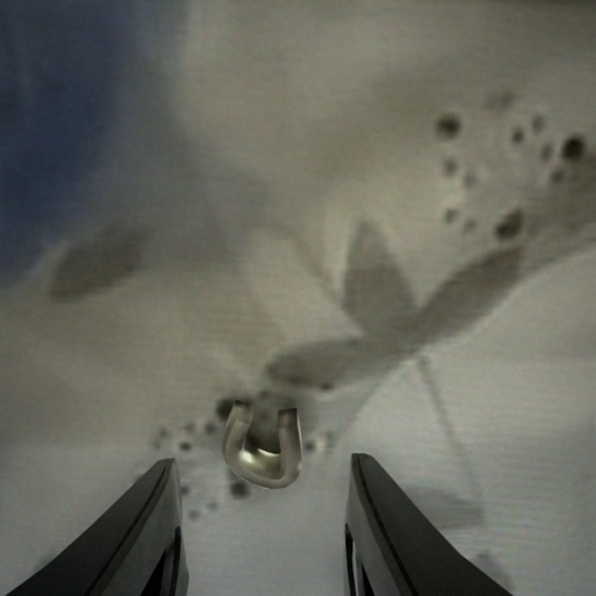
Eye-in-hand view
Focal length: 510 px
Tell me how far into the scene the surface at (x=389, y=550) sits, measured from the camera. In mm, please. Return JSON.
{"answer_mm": 64}
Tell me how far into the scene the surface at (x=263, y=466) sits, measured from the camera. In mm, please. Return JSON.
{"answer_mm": 110}
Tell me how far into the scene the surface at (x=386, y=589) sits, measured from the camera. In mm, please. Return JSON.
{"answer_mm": 62}
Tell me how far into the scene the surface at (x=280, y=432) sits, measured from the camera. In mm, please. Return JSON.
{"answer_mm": 105}
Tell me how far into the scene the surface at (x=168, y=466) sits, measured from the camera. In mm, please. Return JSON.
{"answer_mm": 92}
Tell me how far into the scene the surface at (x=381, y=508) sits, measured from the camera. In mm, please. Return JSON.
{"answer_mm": 76}
